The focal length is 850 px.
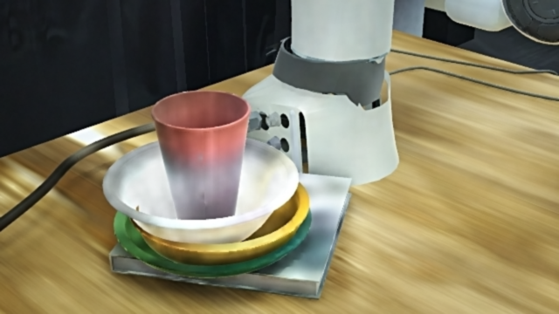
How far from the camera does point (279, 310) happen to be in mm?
749

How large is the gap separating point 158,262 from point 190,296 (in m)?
0.05

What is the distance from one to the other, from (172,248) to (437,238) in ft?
0.89

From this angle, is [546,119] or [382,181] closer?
[382,181]

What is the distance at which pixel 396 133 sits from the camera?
1078mm

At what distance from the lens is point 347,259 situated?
822 mm

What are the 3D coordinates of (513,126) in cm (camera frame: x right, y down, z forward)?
(30.0, -3.9, 109.7)

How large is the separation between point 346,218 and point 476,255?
14.0cm

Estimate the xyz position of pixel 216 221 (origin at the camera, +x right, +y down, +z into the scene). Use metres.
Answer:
(-0.053, 0.053, 0.710)

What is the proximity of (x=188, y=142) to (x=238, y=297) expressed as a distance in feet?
0.49

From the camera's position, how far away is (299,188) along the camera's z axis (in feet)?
2.72

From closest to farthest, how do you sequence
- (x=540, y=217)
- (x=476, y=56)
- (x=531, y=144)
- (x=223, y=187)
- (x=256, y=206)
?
(x=223, y=187), (x=256, y=206), (x=540, y=217), (x=531, y=144), (x=476, y=56)

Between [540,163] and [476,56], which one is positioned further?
[476,56]

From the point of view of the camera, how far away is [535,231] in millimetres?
868

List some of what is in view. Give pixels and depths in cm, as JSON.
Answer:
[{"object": "green plate", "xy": [139, 247], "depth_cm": 79.7}, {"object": "cup", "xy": [199, 175], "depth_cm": 74.5}]

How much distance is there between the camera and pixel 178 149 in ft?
2.41

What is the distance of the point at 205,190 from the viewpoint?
75.4 cm

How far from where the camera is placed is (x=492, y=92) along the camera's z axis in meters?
1.20
